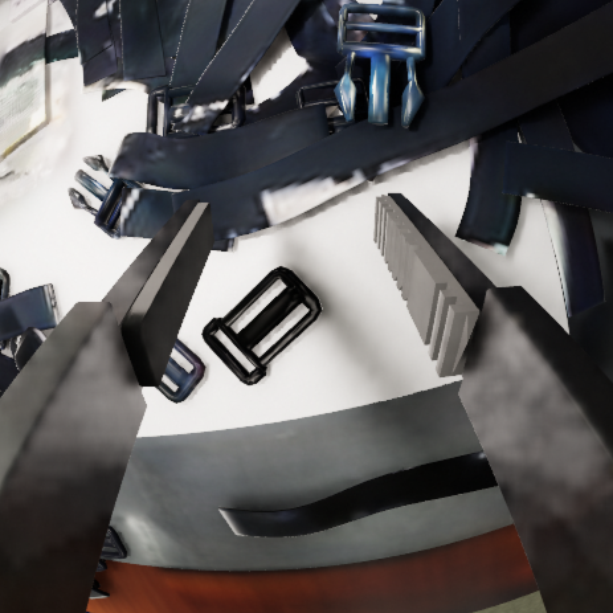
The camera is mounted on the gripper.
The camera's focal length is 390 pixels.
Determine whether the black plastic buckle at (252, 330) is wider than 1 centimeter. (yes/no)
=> yes
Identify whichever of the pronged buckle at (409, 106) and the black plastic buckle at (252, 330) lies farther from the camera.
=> It would be the black plastic buckle.
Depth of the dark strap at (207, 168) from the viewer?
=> Maybe 14.1 centimeters.
